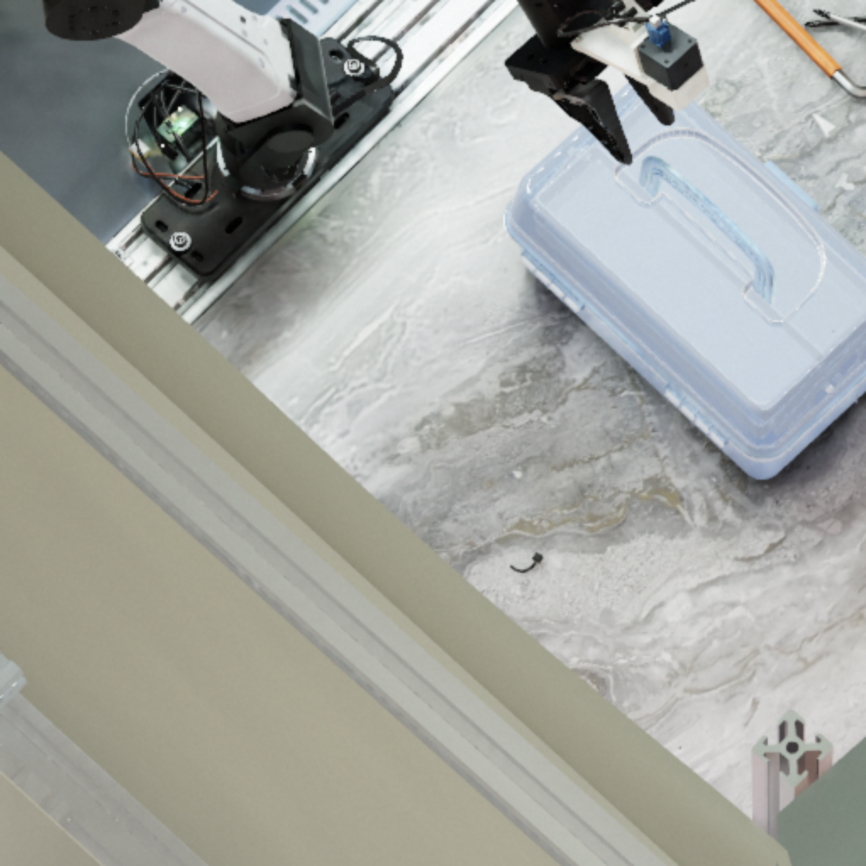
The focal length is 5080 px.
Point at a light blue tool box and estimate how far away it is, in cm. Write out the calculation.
Pixel: (766, 373)
Edge pixels: (566, 137), (852, 404)
Span in pixels = √((852 − 566)² + (404 − 137)²) = 391 px
Actual span ≈ 27.0 cm
Depth = focal length × actual span ÷ span in pixels = 5080 × 27.0 ÷ 391 = 350.8 cm
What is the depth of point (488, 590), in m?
3.54
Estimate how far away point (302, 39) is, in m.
3.51
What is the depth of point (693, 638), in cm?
353.2
